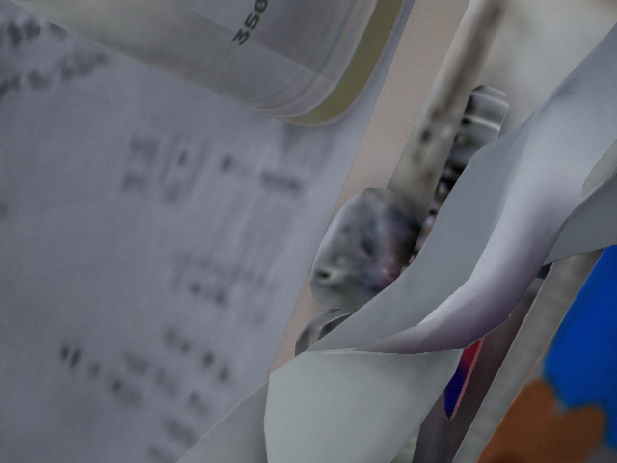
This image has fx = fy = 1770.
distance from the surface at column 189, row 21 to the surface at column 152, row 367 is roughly 0.127 metres
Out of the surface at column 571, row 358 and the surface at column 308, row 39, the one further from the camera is the surface at column 308, row 39.
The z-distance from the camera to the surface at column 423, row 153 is 0.473 metres.
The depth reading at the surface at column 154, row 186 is 0.520 metres.
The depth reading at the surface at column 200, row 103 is 0.517 metres.
